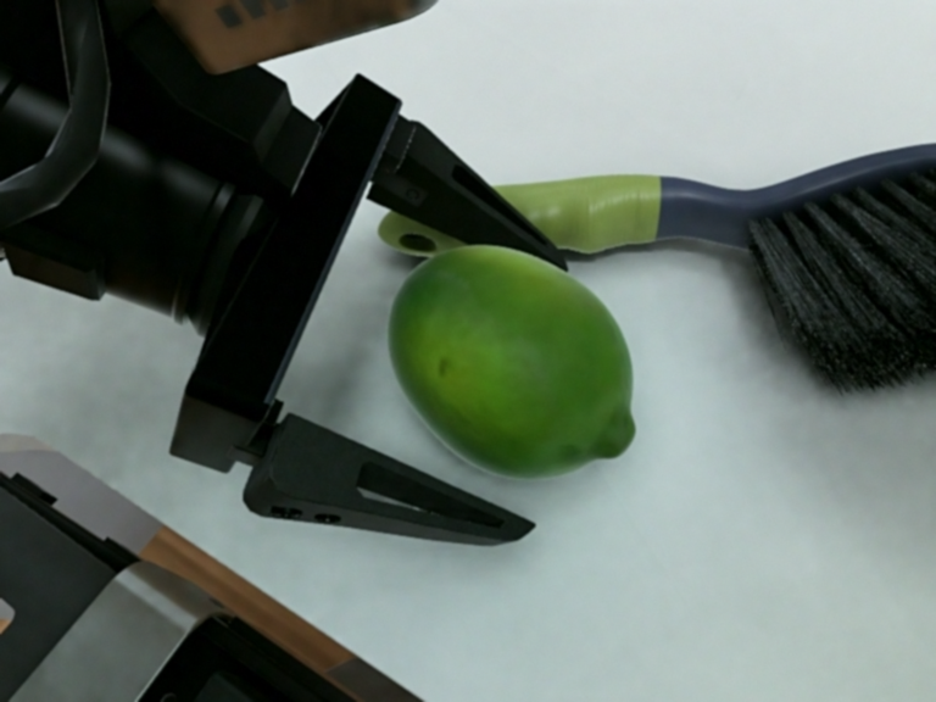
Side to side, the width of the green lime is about 6.2 centimetres.
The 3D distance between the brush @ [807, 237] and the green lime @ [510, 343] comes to 11.9 centimetres.
